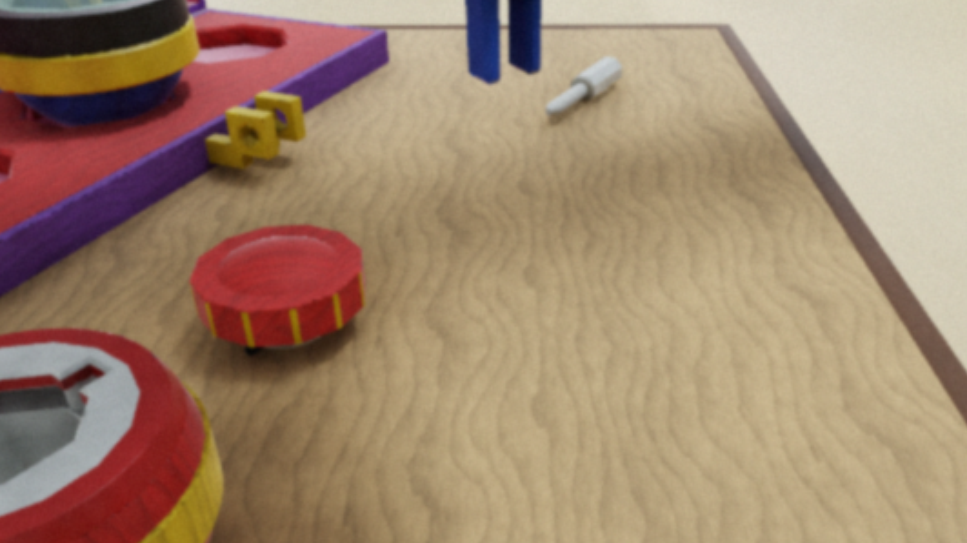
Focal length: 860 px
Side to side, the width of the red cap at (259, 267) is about 45 mm.
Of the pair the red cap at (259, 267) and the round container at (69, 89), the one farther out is the round container.
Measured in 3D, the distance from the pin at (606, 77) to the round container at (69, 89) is 220 mm.
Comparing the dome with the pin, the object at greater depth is the pin.
